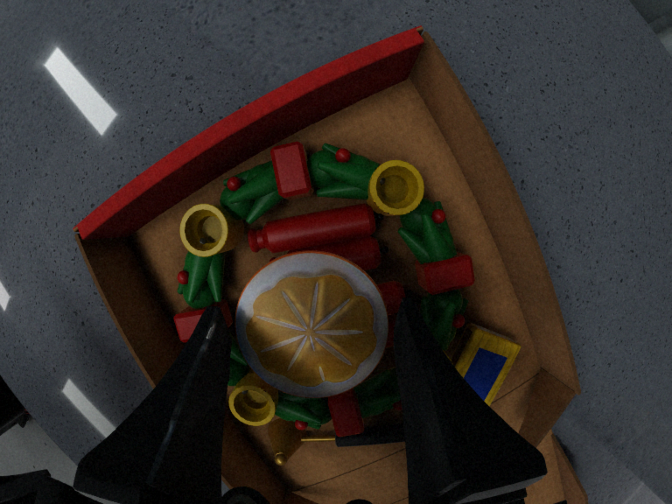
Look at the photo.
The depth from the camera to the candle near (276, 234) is 159 millimeters.
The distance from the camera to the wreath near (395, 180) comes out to 159 millimeters.
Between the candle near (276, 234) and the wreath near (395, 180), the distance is 61 millimeters.
